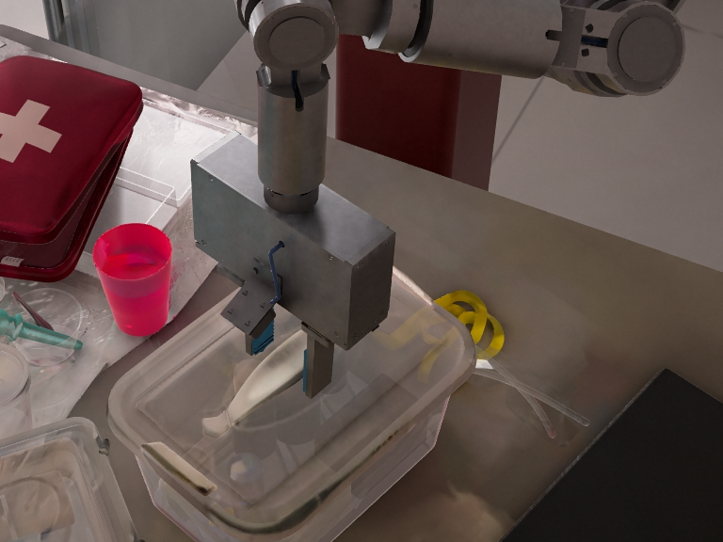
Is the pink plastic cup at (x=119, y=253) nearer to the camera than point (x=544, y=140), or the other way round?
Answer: The pink plastic cup at (x=119, y=253), I think.
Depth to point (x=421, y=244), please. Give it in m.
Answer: Somewhere near 1.36 metres.
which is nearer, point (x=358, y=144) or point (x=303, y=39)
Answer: The closer one is point (x=303, y=39).
